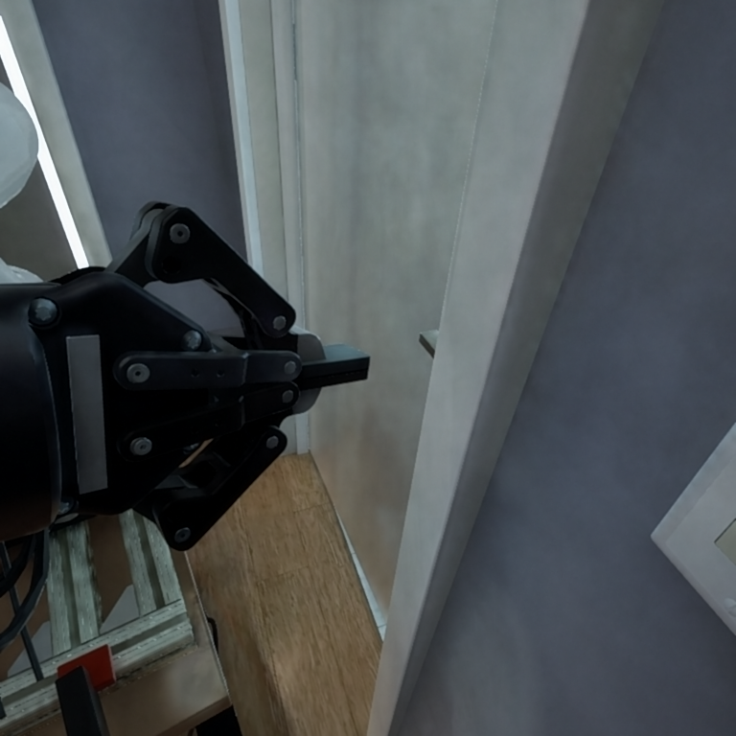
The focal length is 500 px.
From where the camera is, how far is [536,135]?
190 millimetres

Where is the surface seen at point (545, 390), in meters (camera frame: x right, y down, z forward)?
(0.092, 0.012, 0.260)

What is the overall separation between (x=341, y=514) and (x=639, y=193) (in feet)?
4.24

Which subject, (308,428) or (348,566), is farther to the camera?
(308,428)

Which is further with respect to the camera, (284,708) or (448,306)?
(284,708)

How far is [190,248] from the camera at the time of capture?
157mm

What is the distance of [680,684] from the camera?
209mm

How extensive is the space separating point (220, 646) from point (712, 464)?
1.26 m

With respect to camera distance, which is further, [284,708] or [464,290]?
[284,708]

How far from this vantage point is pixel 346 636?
3.941ft

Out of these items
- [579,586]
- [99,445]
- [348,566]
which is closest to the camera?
[99,445]

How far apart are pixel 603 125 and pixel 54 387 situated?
0.682ft

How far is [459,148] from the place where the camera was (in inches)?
20.33

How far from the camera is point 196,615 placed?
51.7cm

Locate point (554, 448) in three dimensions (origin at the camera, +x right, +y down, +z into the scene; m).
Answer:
(0.097, 0.042, 0.261)

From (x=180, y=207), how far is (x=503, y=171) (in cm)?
13.5

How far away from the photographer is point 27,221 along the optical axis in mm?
1105

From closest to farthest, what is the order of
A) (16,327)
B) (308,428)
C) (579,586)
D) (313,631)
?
(16,327), (579,586), (313,631), (308,428)

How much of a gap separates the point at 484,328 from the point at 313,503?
1.31 metres

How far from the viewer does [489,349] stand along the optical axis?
250 millimetres

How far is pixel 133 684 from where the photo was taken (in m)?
0.47

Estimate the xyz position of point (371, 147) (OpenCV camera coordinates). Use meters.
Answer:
(0.005, -0.309, 0.705)

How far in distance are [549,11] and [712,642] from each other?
0.24 meters
